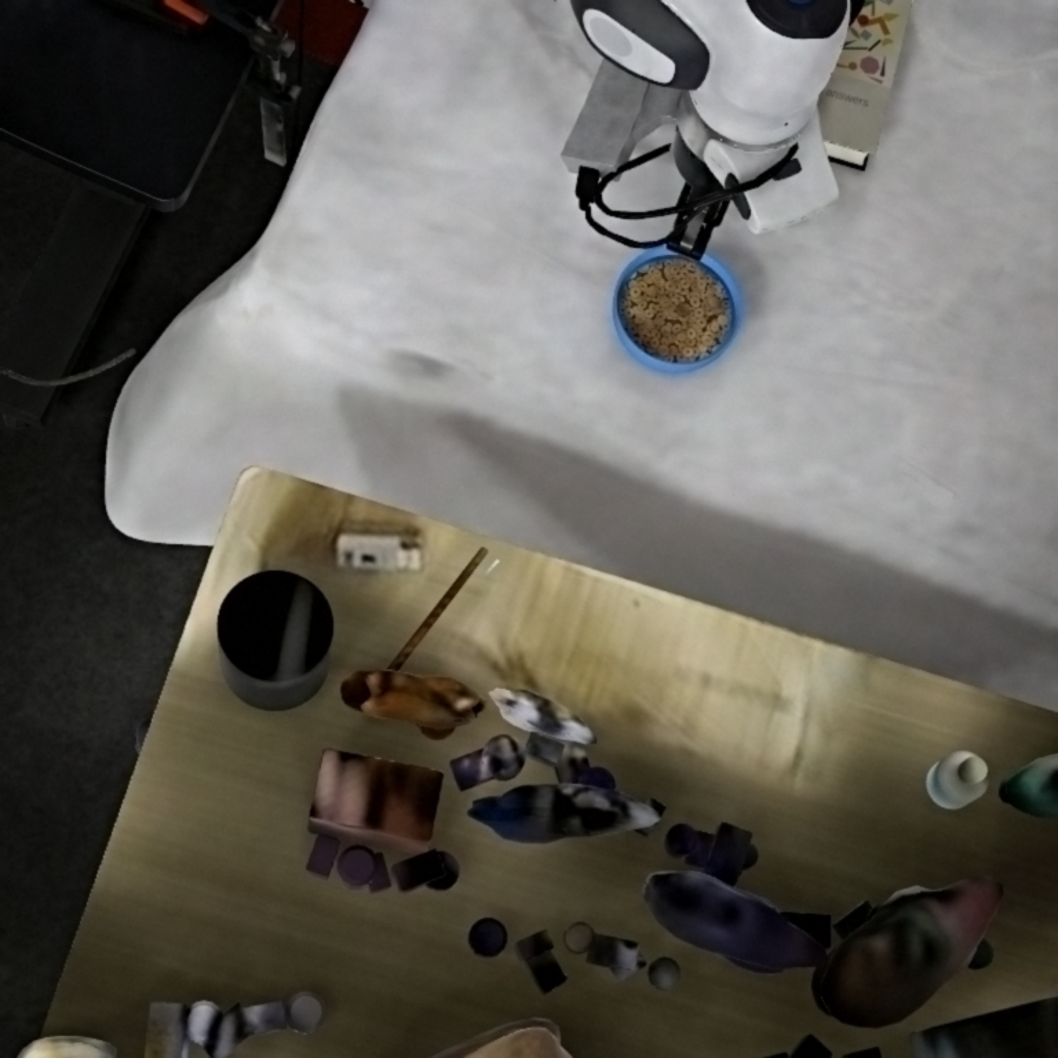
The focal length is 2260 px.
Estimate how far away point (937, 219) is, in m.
1.816
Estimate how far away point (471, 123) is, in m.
1.790
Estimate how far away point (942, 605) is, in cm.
177.9
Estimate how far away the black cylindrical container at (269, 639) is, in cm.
147.4
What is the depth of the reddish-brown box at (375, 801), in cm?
148.3
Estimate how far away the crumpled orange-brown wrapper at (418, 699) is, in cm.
156.5
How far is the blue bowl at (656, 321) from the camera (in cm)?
173.4
